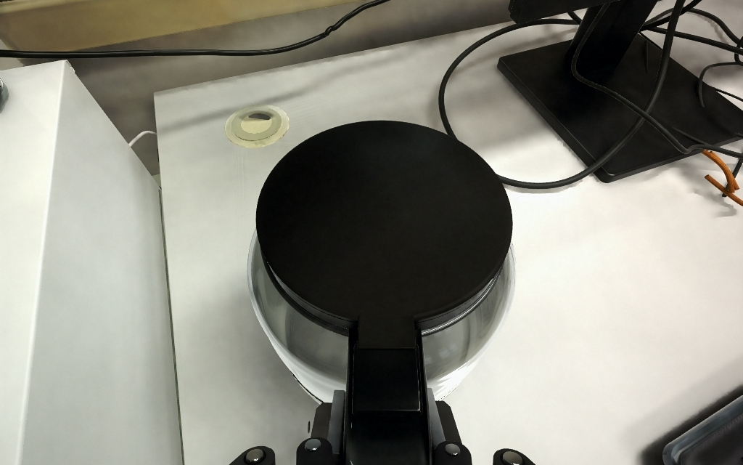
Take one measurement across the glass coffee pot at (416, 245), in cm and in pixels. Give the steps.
True span ~ 12.8 cm
Edges: (249, 292), (514, 292)
Span in the image = 514 - 249 = 265 px
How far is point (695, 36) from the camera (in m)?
0.516
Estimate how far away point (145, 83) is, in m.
0.512
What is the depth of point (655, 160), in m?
0.426
